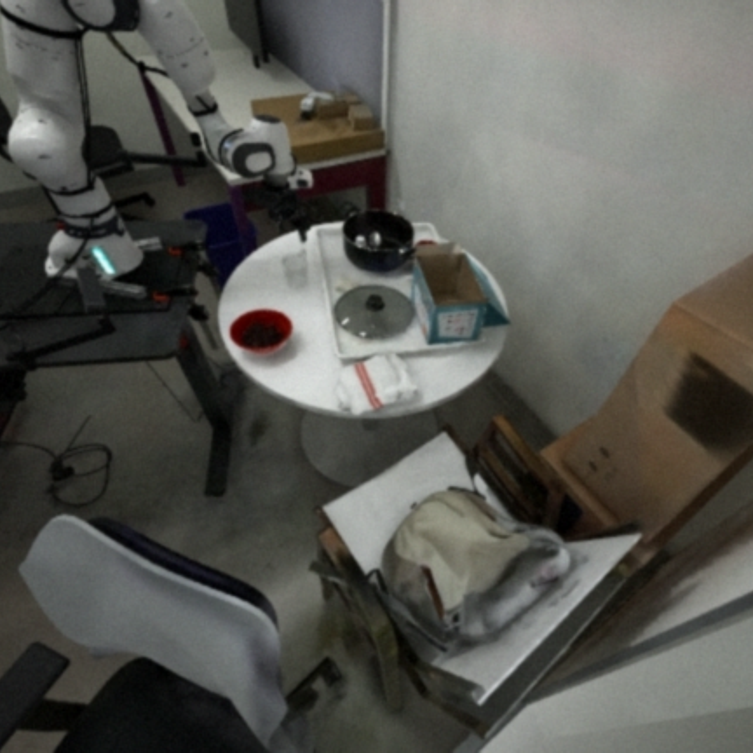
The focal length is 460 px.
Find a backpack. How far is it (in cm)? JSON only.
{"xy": [508, 563], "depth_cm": 90.7}
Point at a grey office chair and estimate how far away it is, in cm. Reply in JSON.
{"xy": [201, 635], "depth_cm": 61.5}
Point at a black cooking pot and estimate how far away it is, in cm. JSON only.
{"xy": [379, 222], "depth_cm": 166.5}
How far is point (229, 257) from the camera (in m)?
2.243
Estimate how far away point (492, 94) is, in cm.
157.2
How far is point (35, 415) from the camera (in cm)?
190.3
